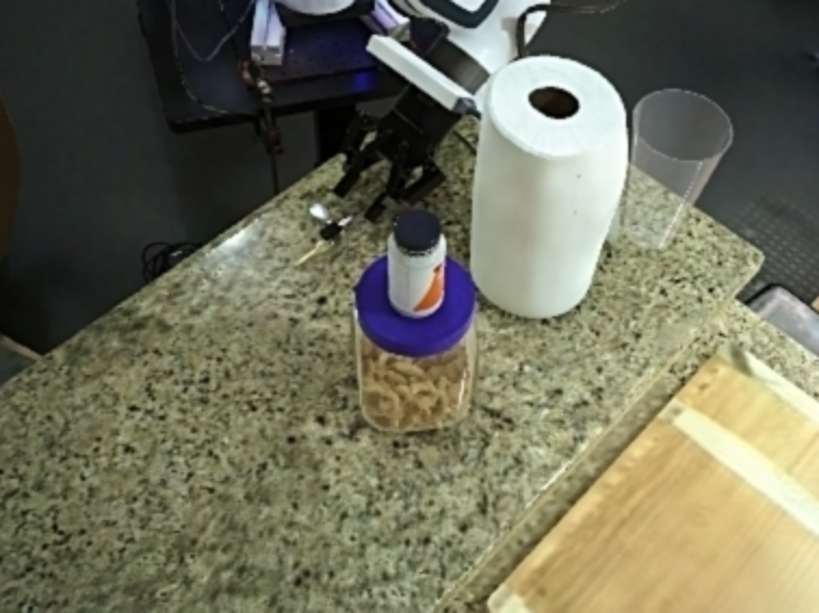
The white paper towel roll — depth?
Approx. 92.7cm
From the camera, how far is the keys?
Approx. 116.9cm
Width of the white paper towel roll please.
Approx. 14.9cm
